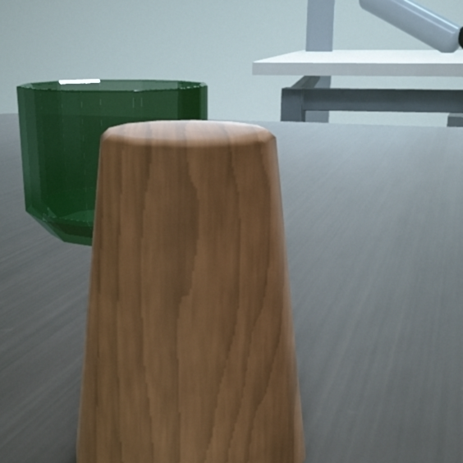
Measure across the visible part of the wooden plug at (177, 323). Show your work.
Physical size ≈ 2.7 cm
Edge pixels: (86, 323), (293, 323)
Size in the image = 293 − 86 = 207 px
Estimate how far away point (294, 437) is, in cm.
9.8
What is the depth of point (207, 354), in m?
0.087
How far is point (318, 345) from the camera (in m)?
0.147
